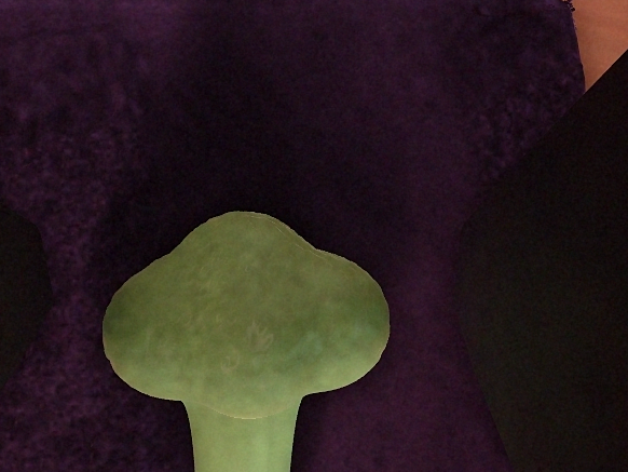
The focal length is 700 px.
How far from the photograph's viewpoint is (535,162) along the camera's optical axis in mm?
60

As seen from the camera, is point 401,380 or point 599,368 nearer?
point 599,368

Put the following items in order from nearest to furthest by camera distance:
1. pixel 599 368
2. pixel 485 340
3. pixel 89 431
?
pixel 599 368 < pixel 485 340 < pixel 89 431

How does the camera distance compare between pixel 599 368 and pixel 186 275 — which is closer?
pixel 599 368

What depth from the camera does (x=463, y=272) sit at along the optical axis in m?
0.09

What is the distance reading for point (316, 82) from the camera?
0.350ft

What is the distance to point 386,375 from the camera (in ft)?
0.34

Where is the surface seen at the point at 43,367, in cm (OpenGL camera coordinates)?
(-3.9, -1.9, -10.2)

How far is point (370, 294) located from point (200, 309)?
2.0 cm

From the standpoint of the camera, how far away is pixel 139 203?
104mm

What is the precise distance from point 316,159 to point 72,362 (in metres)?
0.05

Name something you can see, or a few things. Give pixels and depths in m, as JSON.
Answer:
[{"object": "green vegetable", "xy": [254, 287], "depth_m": 0.076}]

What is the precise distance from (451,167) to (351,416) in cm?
3.9

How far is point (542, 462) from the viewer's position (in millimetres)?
61

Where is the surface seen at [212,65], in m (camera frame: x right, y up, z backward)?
(-0.016, 0.026, -0.107)

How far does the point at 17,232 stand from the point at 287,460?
1.71 inches

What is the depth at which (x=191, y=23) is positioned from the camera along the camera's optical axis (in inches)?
4.25

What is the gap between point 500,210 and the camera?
0.231 feet
